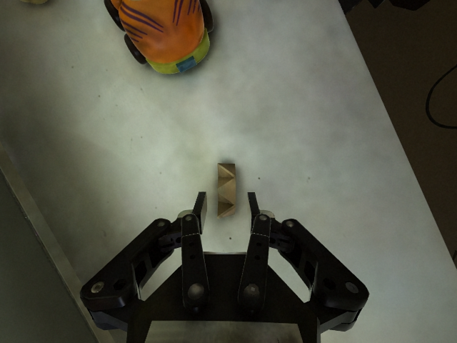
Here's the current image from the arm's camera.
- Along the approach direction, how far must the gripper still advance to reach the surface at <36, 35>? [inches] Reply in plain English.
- The remaining forward travel before the fingers are even with the surface at <36, 35> is 4.3 in.
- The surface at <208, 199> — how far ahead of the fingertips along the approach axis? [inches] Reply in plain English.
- The approach-axis offset between the TCP and the surface at <208, 199> is 1.6 in.
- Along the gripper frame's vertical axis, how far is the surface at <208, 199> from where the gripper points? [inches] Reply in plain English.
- The gripper's vertical error to the surface at <208, 199>, expressed in its own frame, is 1.0 in down.
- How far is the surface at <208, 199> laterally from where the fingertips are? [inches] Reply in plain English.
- The left-right offset of the surface at <208, 199> with respect to the end effector is 0.9 in left.
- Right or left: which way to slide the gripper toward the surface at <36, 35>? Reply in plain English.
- From the hand's current position, the surface at <36, 35> is to the left.
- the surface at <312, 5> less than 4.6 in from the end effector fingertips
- No.
